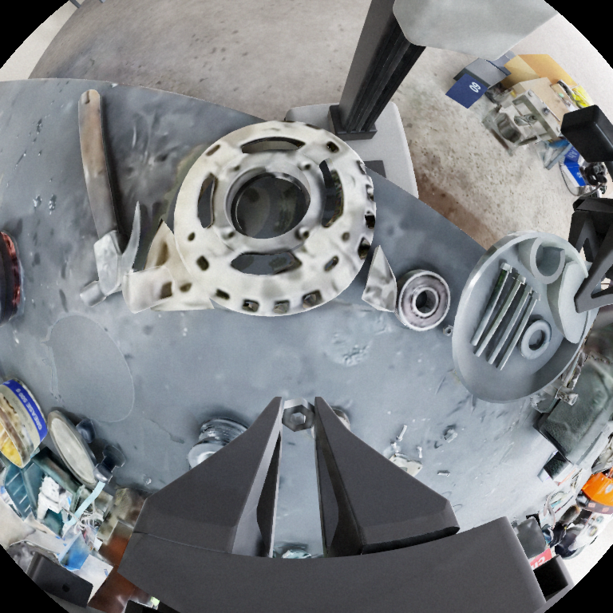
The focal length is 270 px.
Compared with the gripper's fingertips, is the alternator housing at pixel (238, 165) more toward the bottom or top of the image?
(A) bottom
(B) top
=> B
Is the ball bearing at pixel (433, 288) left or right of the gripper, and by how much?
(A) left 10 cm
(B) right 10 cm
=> B
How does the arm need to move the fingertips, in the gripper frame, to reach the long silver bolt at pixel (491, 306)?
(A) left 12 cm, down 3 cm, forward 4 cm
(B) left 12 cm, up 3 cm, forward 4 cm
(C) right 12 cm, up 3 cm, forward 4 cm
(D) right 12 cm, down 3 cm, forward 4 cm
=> C
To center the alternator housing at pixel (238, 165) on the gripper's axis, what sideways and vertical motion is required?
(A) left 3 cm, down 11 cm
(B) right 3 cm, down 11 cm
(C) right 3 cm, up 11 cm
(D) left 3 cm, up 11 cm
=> D
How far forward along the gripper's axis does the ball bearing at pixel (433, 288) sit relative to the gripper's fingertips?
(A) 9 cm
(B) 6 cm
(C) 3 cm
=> A
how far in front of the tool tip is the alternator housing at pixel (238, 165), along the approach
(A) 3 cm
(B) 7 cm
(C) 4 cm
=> B
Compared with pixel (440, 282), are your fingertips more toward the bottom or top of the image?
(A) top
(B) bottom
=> B
